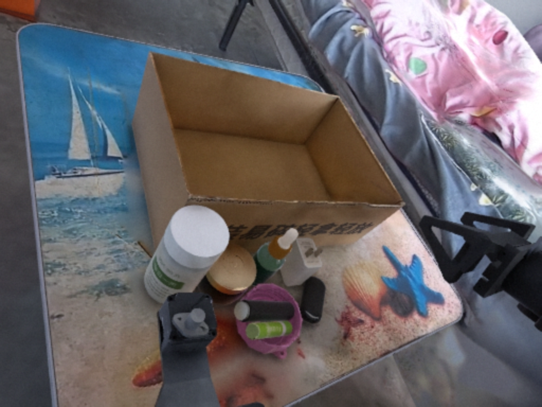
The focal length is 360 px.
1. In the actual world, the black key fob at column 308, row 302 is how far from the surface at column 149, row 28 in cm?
143
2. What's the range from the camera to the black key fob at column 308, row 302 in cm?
42
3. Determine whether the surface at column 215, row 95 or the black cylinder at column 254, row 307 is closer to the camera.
black cylinder at column 254, row 307
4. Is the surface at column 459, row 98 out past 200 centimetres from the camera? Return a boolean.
False
